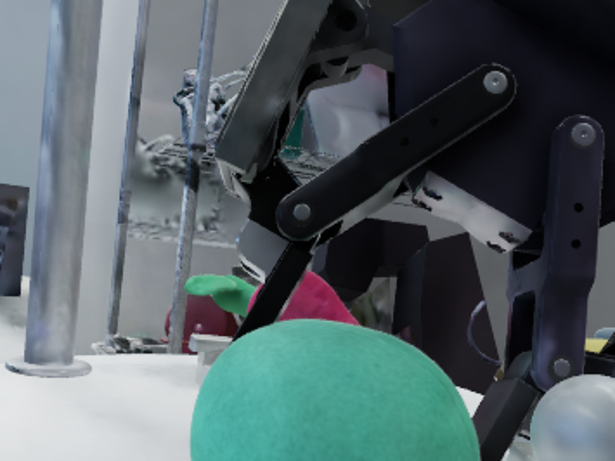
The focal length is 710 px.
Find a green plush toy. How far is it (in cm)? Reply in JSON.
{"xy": [383, 449], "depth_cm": 14.1}
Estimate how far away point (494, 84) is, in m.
0.17
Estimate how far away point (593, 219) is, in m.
0.17
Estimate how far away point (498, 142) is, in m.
0.18
